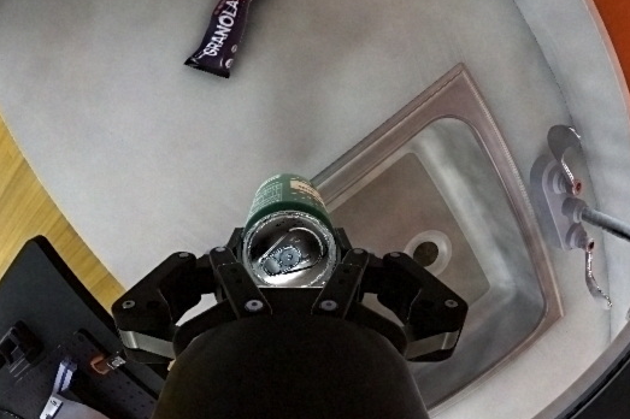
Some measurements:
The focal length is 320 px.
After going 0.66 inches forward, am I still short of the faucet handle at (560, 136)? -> yes
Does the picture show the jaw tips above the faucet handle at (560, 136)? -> no
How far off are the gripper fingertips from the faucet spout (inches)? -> 14.2
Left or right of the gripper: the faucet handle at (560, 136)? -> right
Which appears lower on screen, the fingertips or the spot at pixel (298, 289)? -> the spot at pixel (298, 289)
